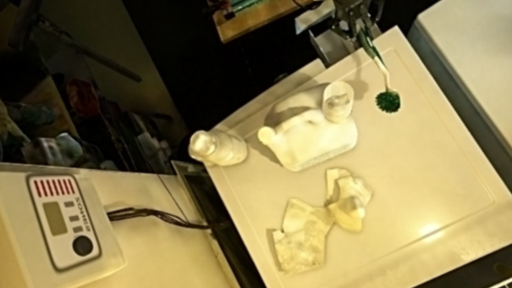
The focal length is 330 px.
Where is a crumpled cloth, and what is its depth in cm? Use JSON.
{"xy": [297, 224], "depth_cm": 96.7}
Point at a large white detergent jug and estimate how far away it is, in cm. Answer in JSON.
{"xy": [295, 121], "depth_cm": 73.4}
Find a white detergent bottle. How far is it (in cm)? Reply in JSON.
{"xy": [234, 148], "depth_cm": 93.0}
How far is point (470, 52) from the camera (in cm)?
95.4
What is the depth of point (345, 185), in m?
0.90
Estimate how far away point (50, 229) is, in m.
0.50
